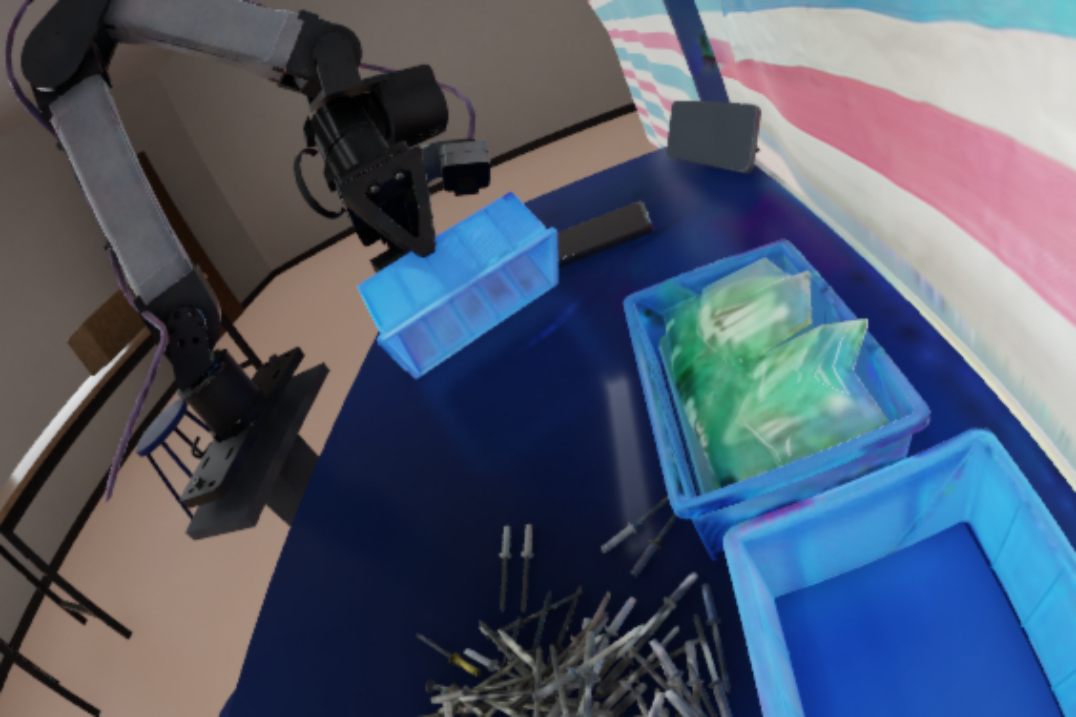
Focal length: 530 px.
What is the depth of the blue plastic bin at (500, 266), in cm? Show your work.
Real size ~ 14.1 cm
Edge pixels: (377, 338), (544, 227)
Size in pixels = sqrt((544 - 377)**2 + (338 - 227)**2) = 201 px
Depth = focal length * real size / size in pixels = 530 * 14.1 / 201 = 37.2 cm
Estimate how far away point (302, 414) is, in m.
0.45
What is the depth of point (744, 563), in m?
0.14
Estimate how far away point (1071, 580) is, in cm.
8.9
